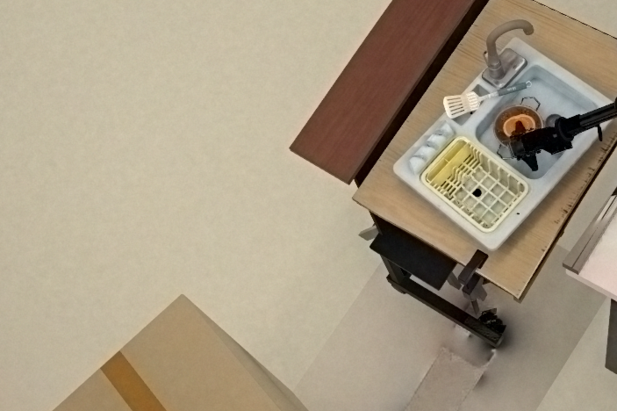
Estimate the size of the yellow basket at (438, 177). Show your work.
Real size ≈ 18.5 cm
Edge pixels: (439, 155), (510, 212)
Apparent size = √((510 − 439)² + (212 − 155)²) = 91 px
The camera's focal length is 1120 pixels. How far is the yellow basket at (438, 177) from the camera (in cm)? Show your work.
Distance = focal length × real size / apparent size = 1120 × 18.5 / 91 = 227.7 cm
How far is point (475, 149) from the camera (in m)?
2.238
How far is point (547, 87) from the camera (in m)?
2.323
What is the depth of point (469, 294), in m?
2.259
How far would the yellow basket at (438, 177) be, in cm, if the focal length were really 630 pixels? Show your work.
Distance = focal length × real size / apparent size = 630 × 18.5 / 91 = 128.1 cm
